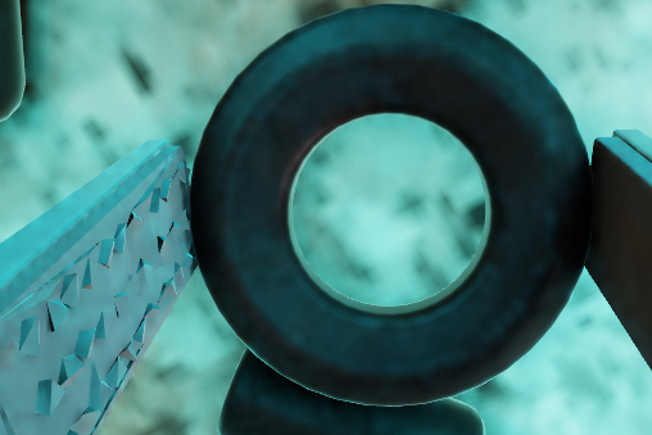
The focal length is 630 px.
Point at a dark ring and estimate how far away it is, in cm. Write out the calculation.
Position in the image: (402, 67)
Endpoints: (188, 205), (592, 205)
Span in the image = 592 − 188 = 404 px
Physical span ≈ 5.8 cm
Distance = focal length × physical span / span in the image = 630 × 5.8 / 404 = 9.0 cm
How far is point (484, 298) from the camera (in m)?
0.093
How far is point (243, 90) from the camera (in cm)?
8.8
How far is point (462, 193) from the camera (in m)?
0.120
